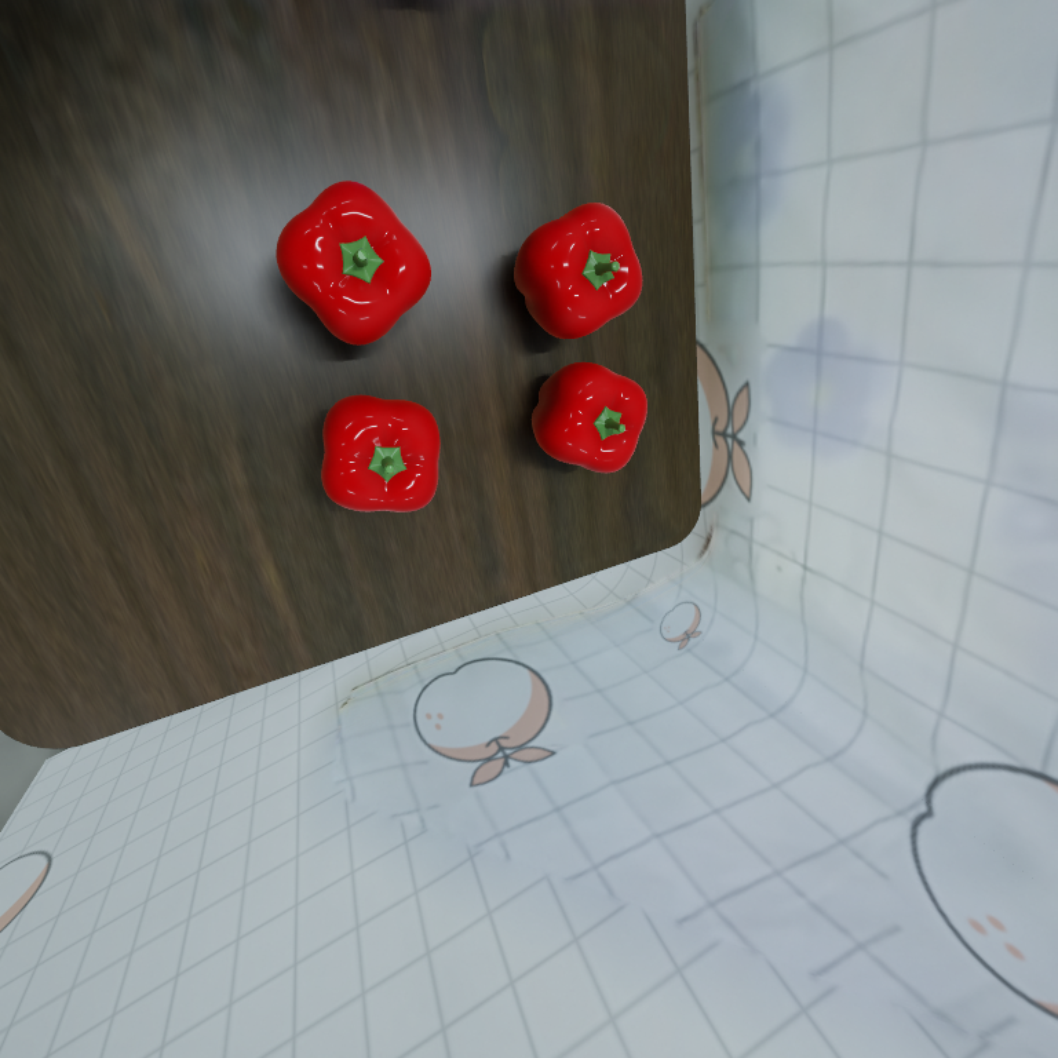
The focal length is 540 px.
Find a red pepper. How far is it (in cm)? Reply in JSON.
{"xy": [561, 255], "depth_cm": 33.1}
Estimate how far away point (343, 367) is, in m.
0.387
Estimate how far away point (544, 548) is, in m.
0.496
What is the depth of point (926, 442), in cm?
40.1
